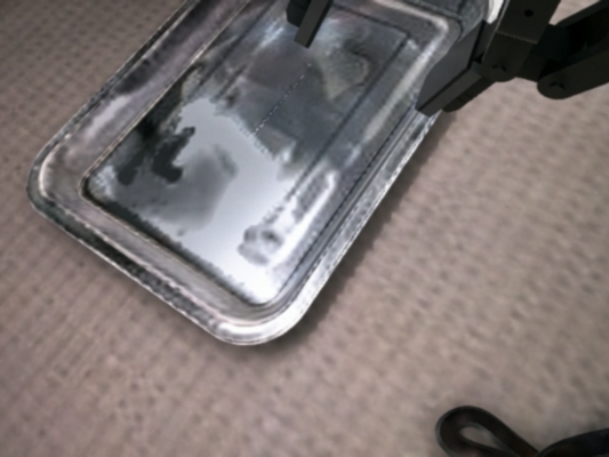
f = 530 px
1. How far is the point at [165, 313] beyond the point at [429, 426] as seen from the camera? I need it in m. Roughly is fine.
0.04 metres
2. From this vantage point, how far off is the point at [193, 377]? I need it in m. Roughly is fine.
0.24 metres
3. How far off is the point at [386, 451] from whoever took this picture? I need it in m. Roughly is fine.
0.22 metres
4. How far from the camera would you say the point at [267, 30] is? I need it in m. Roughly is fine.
0.33 metres
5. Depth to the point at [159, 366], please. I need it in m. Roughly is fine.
0.25 metres
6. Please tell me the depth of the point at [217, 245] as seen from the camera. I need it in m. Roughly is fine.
0.27 metres
